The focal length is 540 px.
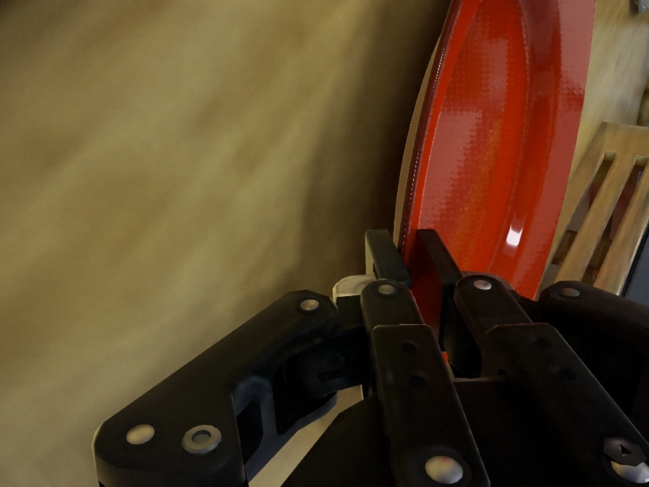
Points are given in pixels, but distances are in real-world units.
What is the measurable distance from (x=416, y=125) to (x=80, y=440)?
132mm

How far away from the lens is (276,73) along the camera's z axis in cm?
14.3

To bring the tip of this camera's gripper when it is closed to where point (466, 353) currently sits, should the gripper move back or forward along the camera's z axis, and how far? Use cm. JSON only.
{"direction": "back", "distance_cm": 4.3}

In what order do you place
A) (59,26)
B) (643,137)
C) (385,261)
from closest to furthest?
(59,26)
(385,261)
(643,137)

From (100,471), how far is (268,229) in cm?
8.6

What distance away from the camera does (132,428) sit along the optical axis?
85 mm

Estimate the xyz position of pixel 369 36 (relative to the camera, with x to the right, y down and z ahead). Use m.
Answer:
(0.014, -0.066, 0.173)

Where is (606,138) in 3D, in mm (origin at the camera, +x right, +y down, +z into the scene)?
(254, -94, 494)

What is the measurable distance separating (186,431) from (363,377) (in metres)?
0.052

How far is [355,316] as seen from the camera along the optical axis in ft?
0.415

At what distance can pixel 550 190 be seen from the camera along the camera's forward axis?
34.8 centimetres

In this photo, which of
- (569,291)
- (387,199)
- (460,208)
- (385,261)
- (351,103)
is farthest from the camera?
(460,208)

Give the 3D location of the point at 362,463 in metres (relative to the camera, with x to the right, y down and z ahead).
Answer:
(0.006, 0.033, 0.082)

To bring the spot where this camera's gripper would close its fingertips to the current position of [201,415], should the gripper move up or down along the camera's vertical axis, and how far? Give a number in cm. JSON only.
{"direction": "down", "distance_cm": 2.4}

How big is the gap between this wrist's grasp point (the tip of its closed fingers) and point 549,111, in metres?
0.201

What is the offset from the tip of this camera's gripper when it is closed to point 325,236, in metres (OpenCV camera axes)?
(-0.024, -0.007, 0.010)

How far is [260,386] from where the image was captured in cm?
10.4

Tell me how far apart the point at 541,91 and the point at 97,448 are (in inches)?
11.99

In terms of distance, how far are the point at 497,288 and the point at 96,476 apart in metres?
0.105

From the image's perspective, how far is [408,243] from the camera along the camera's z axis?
15.2 cm

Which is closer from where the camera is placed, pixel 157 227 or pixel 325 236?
pixel 157 227

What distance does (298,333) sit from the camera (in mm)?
112

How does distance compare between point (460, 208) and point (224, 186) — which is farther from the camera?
point (460, 208)

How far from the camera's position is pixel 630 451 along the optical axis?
7.4 cm

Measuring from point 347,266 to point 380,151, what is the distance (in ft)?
0.144

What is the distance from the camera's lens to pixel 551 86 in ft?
1.025

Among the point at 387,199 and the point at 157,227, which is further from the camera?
the point at 387,199
